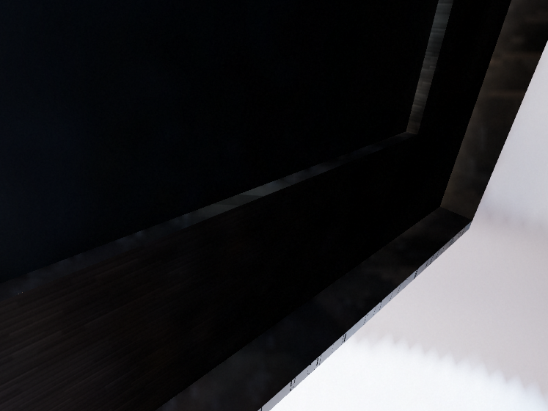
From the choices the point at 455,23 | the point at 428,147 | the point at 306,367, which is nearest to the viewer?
the point at 306,367

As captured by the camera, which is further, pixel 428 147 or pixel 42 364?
pixel 428 147

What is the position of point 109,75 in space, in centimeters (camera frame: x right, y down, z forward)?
(-44.2, -34.8, 87.0)

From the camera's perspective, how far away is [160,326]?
1276mm

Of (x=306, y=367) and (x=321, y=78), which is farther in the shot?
(x=306, y=367)

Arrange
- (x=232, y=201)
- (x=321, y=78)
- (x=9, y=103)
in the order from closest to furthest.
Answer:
(x=9, y=103) < (x=232, y=201) < (x=321, y=78)

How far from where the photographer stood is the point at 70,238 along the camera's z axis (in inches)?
38.53

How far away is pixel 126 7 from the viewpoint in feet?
2.729

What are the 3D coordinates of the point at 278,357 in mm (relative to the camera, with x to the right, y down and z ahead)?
(23, 798, 1718)

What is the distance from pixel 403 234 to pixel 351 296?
2.972 ft

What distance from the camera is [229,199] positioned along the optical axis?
1.331m

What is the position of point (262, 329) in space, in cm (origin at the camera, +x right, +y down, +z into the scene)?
(-6.6, 68.9, 181.4)

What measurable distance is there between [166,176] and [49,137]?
14.03 inches

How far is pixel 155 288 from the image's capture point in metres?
1.180

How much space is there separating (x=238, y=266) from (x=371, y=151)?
0.999 m

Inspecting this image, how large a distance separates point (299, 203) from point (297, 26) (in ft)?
2.448

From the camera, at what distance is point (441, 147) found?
8.183 feet

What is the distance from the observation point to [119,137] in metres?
0.953

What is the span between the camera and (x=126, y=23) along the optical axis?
846mm

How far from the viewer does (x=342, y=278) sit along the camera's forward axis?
2233mm

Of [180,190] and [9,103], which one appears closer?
[9,103]

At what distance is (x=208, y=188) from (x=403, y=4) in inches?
52.24

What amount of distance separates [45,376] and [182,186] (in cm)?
73.8
